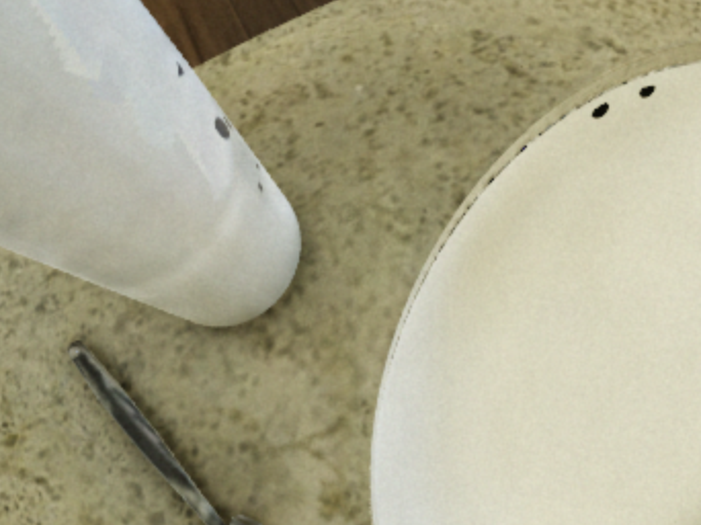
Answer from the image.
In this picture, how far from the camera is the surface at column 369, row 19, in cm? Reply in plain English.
The depth is 28.6cm.
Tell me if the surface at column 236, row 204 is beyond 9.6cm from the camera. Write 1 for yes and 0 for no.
1
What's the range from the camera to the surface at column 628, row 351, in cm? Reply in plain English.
Close to 37.2cm.
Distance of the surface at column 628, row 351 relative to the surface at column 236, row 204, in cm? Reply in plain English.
I get 30.6cm.
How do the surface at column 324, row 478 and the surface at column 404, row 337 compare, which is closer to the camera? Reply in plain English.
Going with the surface at column 324, row 478.
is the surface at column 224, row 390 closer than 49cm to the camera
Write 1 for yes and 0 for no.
1
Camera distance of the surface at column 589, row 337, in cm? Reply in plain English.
About 37.2cm from the camera.
